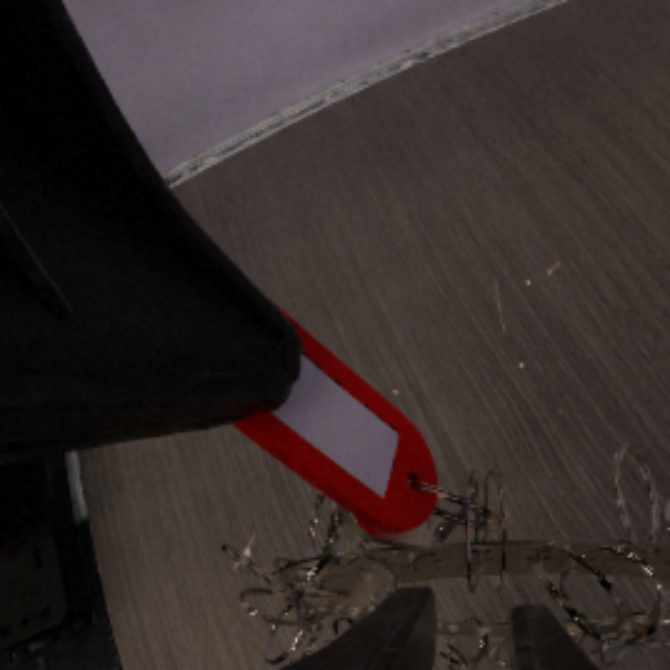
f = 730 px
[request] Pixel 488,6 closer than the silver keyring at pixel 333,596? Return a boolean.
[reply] false
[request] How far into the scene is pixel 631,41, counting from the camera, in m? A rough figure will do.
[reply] Close to 0.50 meters.
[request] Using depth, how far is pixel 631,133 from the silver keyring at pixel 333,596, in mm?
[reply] Roughly 389 millimeters in a straight line.
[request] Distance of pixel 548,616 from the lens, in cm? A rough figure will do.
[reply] Close to 10 centimeters.
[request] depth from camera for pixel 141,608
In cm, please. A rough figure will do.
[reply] 40 centimeters.
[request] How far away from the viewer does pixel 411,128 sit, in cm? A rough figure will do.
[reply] I'd estimate 53 centimeters.
